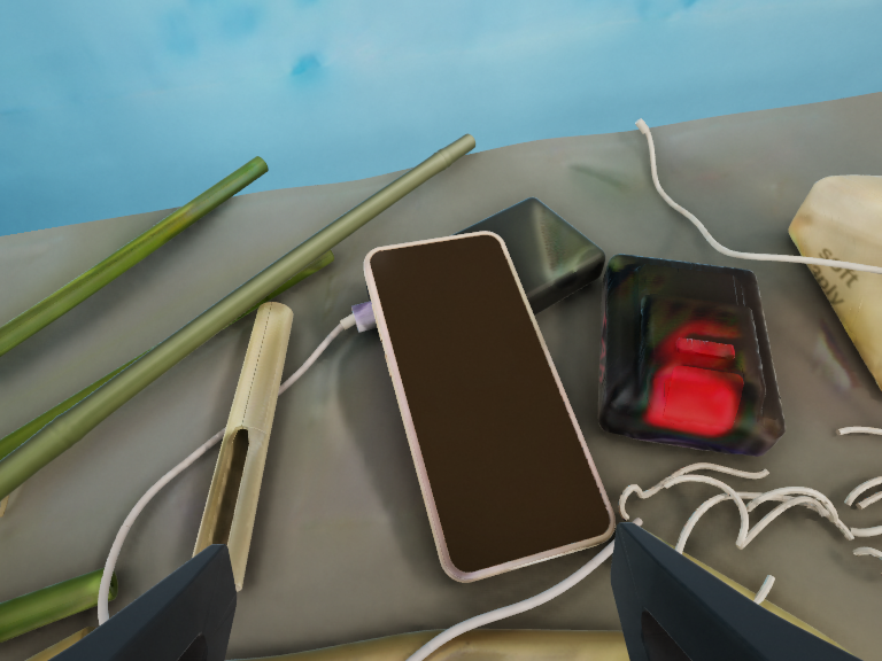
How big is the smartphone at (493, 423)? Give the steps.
True size ≈ 17.0 cm
Opposite edges: (439, 237), (534, 563)
Size in pixels = √((534 - 439)² + (563 - 237)²) = 340 px
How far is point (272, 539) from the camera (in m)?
0.261
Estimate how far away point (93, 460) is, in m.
0.286
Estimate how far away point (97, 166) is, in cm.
86.1
